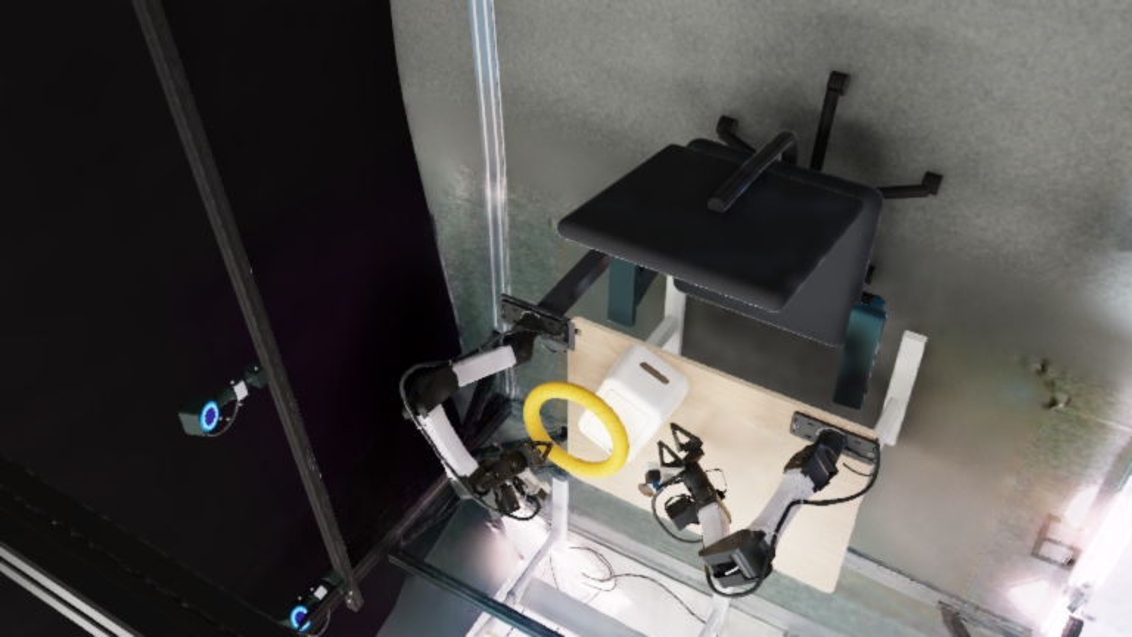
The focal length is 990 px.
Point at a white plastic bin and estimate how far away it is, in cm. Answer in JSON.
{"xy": [640, 416], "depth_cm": 232.3}
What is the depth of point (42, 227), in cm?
230.0
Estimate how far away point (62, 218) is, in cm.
234.0
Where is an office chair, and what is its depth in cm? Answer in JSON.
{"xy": [740, 223], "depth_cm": 182.3}
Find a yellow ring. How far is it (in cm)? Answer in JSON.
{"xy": [559, 390], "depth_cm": 231.5}
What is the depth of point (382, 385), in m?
3.438
